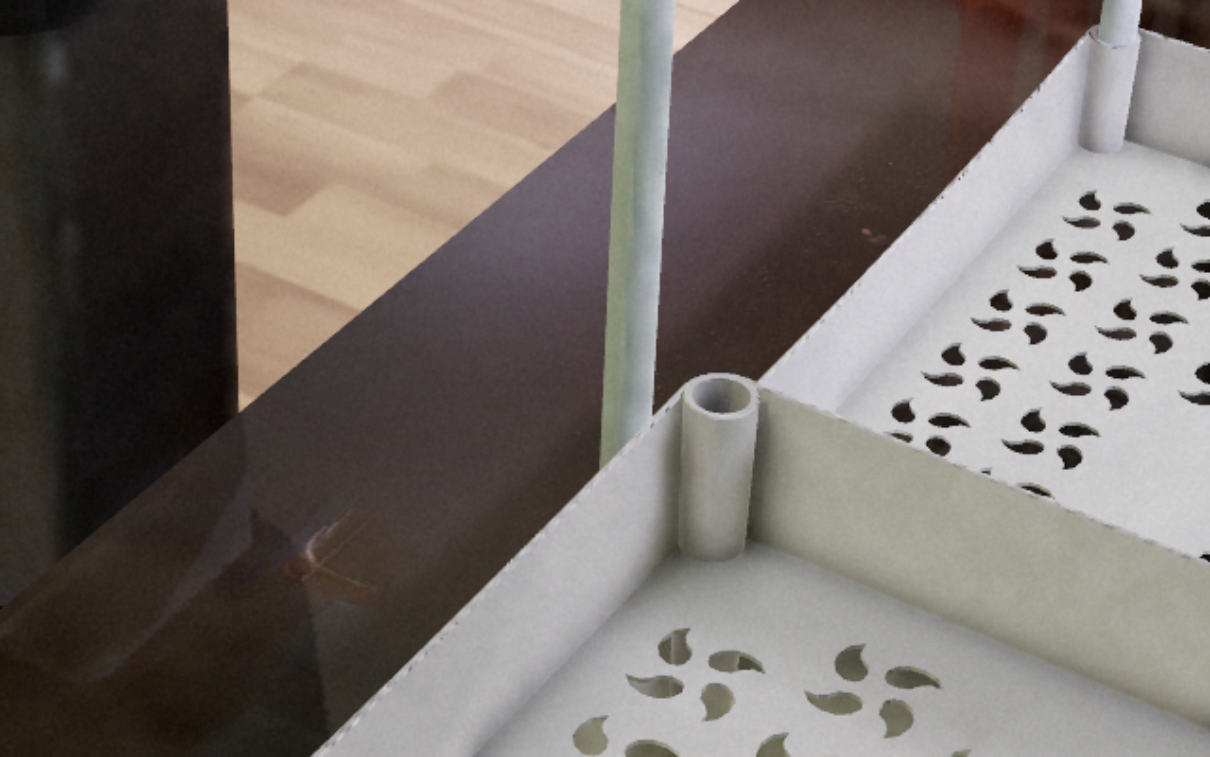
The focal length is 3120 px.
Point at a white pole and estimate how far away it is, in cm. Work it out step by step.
Position in the image: (632, 262)
Edge pixels: (610, 234), (661, 236)
Size in pixels = sqrt((661 - 610)^2 + (236 - 234)^2) = 51 px
Actual size ≈ 1.2 cm
Distance = focal length * actual size / size in pixels = 3120 * 1.2 / 51 = 73.4 cm
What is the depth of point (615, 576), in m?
0.705
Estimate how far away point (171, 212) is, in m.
0.985
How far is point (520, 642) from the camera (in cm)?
67.2
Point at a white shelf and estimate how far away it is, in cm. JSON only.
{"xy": [1139, 129], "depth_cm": 108.0}
